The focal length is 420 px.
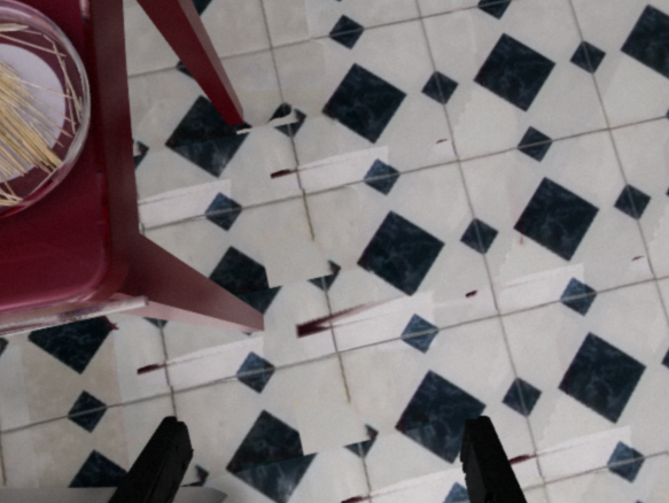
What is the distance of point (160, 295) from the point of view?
1.184 feet

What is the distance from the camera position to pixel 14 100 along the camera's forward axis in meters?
0.305

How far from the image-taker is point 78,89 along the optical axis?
0.309 metres

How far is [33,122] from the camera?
305 millimetres

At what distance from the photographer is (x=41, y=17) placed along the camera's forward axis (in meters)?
0.311

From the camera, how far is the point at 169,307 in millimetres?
382

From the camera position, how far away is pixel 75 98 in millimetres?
303

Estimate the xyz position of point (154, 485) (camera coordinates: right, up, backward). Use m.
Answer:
(-0.044, -0.060, -0.101)

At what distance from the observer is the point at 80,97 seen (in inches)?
12.03

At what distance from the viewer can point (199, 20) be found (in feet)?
2.089
